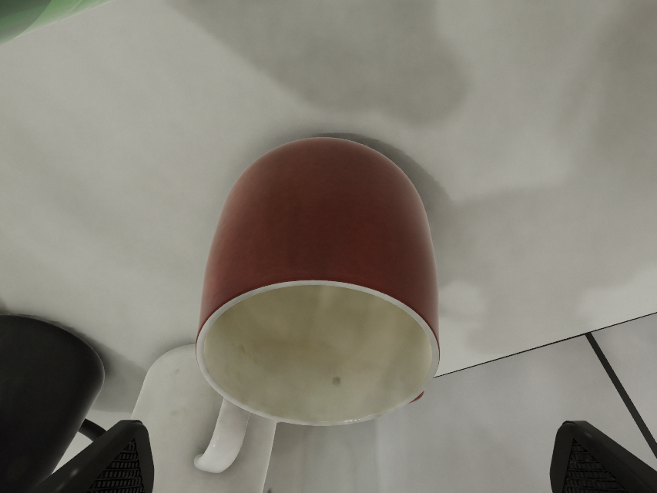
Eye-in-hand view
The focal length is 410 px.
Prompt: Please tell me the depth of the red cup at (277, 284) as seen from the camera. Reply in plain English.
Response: The distance between the lens and the red cup at (277, 284) is 0.109 metres.

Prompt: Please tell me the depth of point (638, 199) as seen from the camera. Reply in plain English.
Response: The distance between the lens and point (638, 199) is 0.193 metres.

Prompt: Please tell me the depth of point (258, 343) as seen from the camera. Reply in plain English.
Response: The distance between the lens and point (258, 343) is 0.177 metres.

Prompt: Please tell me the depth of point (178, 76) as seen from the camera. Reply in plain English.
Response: The distance between the lens and point (178, 76) is 0.163 metres.

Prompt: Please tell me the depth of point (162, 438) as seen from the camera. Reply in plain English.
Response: The distance between the lens and point (162, 438) is 0.221 metres.

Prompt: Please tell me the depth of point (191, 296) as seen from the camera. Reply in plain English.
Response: The distance between the lens and point (191, 296) is 0.243 metres.

